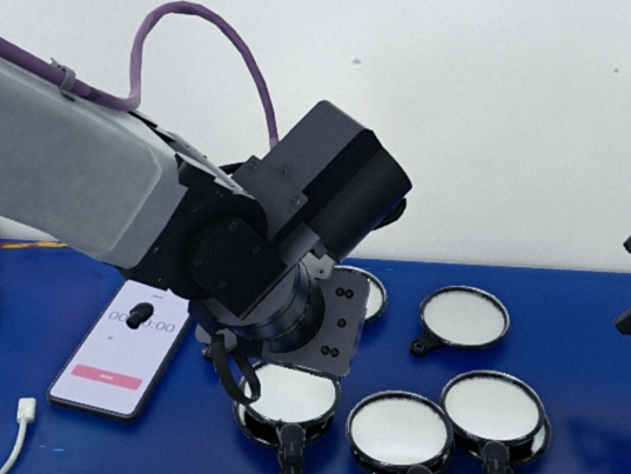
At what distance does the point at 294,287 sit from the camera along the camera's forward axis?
0.443m

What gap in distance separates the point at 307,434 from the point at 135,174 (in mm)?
367

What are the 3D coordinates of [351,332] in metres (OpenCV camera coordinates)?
(0.023, 0.059, 0.532)

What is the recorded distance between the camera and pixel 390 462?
24.23 inches

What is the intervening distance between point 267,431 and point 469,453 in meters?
0.155

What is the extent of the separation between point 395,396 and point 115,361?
23.6 cm

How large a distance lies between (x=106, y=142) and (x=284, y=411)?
1.202 ft

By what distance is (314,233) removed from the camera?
0.441 meters

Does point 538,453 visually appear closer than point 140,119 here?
No

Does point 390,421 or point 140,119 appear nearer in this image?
point 140,119

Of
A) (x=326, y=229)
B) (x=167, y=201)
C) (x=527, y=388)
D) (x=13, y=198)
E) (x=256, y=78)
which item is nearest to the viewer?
(x=13, y=198)

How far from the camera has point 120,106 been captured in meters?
0.363

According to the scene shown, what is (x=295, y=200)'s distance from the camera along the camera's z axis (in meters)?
0.425

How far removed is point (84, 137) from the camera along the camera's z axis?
32.3 centimetres

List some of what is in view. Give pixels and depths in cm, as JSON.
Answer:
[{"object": "round mirror", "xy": [454, 309], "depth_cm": 77.0}]

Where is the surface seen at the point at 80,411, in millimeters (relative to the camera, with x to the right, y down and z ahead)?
(-188, 139, 680)

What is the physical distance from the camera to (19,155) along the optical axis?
31.0cm

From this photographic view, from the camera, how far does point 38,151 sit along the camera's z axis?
0.314m
